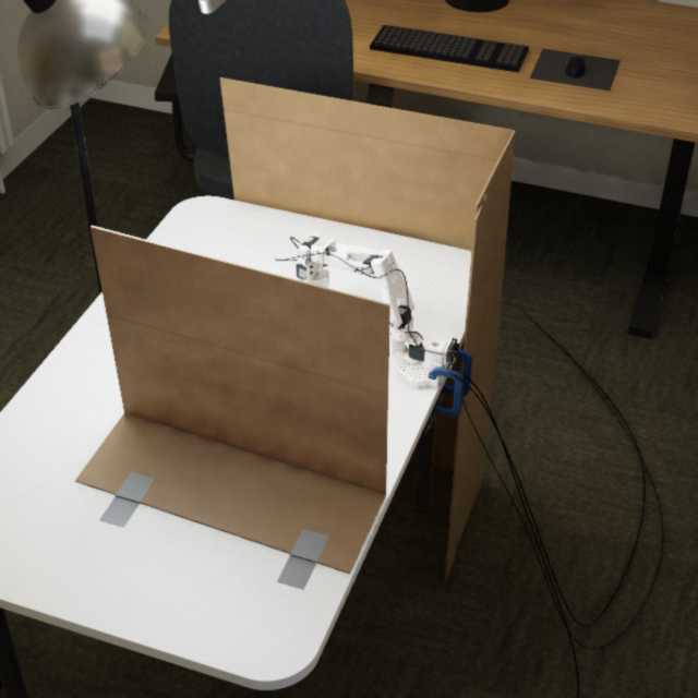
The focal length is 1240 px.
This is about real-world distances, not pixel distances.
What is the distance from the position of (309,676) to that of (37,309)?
157.3 cm

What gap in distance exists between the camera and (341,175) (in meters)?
2.739

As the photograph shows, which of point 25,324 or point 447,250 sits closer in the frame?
point 447,250

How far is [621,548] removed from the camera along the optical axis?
120.50 inches

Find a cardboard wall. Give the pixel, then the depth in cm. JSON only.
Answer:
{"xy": [432, 177], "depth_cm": 265.7}

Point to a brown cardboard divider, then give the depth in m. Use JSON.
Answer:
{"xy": [297, 452], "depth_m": 2.205}

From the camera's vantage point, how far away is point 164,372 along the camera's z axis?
221.3 centimetres

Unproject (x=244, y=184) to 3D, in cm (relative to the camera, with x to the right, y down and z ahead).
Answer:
(-24.1, -37.9, 286.0)

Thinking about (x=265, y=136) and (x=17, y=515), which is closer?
(x=17, y=515)

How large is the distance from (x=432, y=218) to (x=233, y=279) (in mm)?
853

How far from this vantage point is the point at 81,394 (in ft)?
7.826

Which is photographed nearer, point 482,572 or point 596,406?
point 482,572

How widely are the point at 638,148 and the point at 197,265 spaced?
2.479m

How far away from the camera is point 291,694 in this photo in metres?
2.736

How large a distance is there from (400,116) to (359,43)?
1044 millimetres

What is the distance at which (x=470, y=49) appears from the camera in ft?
11.379

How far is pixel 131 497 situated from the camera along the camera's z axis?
2174mm

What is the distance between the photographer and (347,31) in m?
3.037

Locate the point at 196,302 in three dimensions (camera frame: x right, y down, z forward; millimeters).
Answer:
(-253, -77, 2061)
